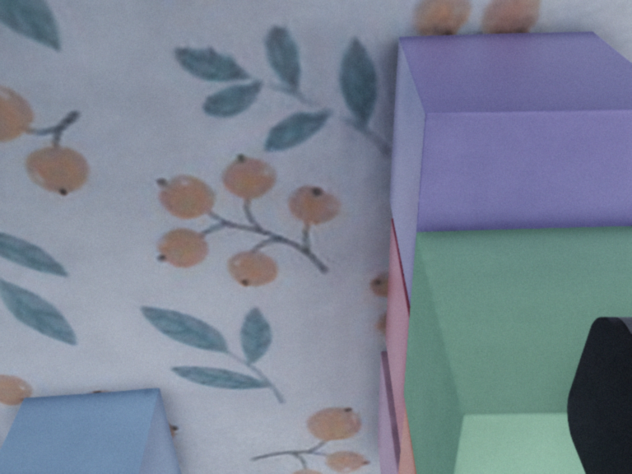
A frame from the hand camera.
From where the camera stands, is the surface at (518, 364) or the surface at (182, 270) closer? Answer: When the surface at (518, 364) and the surface at (182, 270) are compared by distance to the camera, the closer is the surface at (518, 364).
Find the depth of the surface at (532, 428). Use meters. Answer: The z-distance from the camera to the surface at (532, 428) is 0.134m.
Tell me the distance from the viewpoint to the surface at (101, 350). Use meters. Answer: The surface at (101, 350) lies at roughly 0.313m from the camera.
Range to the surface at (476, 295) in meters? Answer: From the viewpoint of this photo, the surface at (476, 295) is 0.164m away.
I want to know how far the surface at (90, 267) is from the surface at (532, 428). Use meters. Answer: The Euclidean distance from the surface at (90, 267) to the surface at (532, 428) measures 0.211m.
